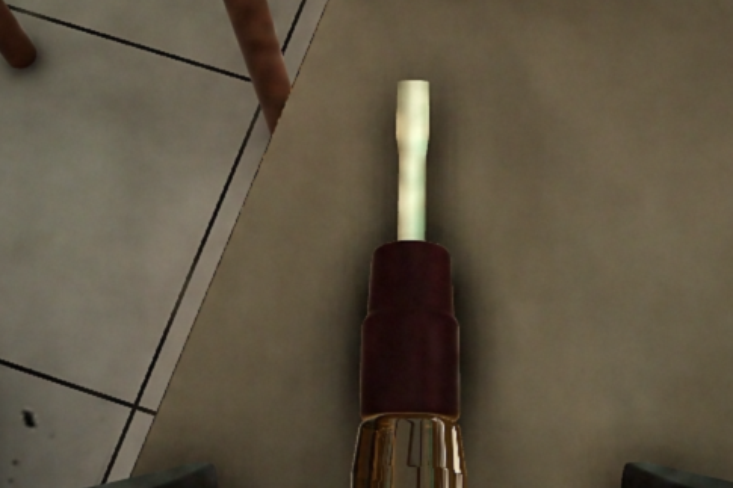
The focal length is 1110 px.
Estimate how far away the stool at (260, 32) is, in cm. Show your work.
Physical size ~ 2.7 cm
Edge pixels: (237, 40), (274, 28)
Apparent size = sqrt((274 - 237)**2 + (40 - 28)**2) = 39 px
Distance from the camera = focal length * physical size / apparent size = 1110 * 2.7 / 39 = 76.8 cm
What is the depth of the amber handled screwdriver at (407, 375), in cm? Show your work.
Physical size ~ 1.1 cm
Edge pixels: (359, 375), (459, 375)
Apparent size = 459 - 359 = 100 px
Distance from the camera = focal length * physical size / apparent size = 1110 * 1.1 / 100 = 12.2 cm
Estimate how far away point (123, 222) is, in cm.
93.3
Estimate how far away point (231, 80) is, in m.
0.971
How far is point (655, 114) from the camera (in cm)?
14.2
